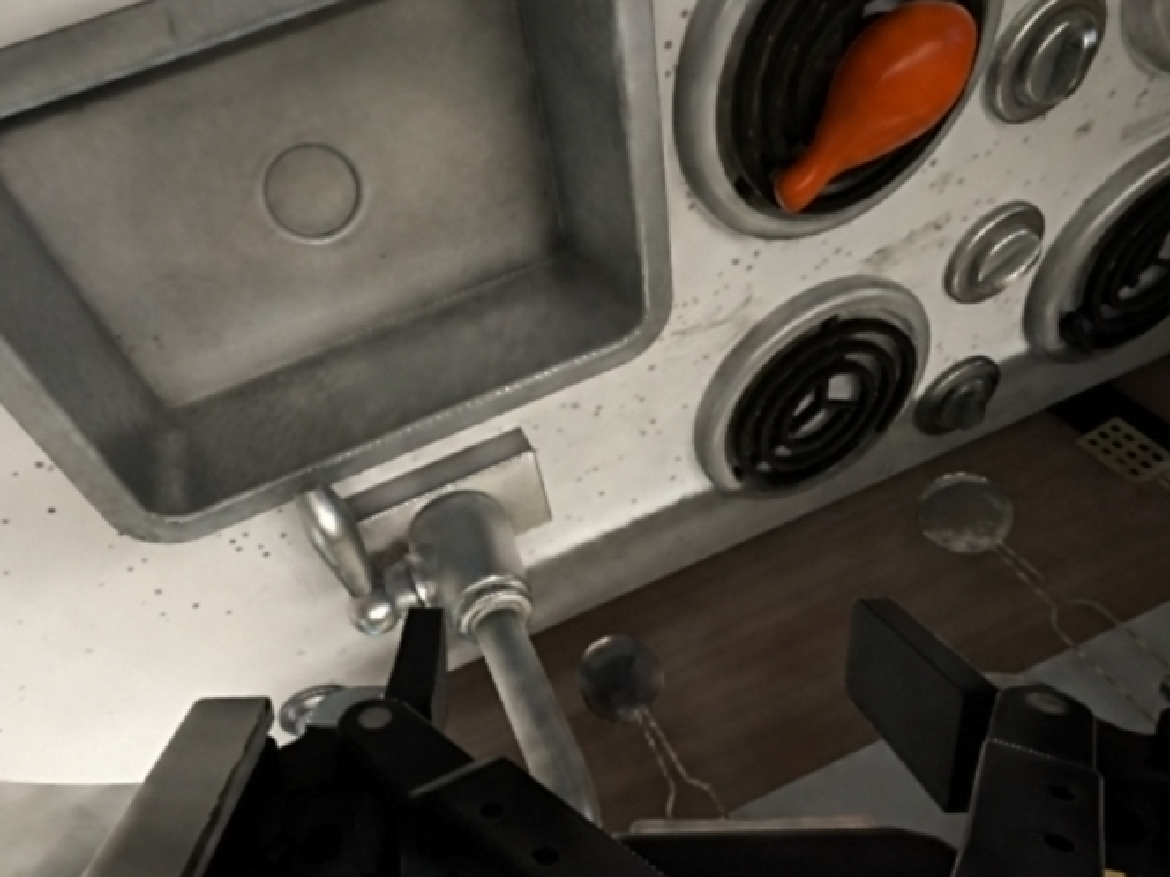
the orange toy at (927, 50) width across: 3.6 cm.
